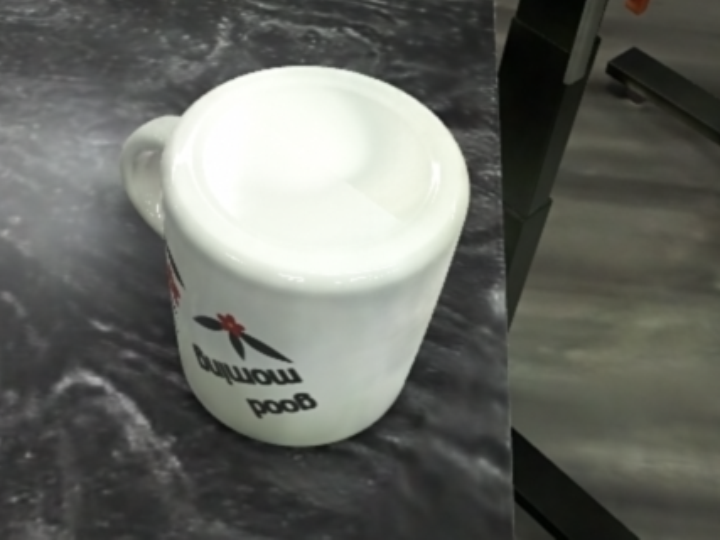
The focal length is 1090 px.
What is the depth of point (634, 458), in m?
1.532
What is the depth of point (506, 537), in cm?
38.0
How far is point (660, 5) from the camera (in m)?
2.250
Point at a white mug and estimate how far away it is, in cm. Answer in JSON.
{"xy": [275, 341], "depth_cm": 34.1}
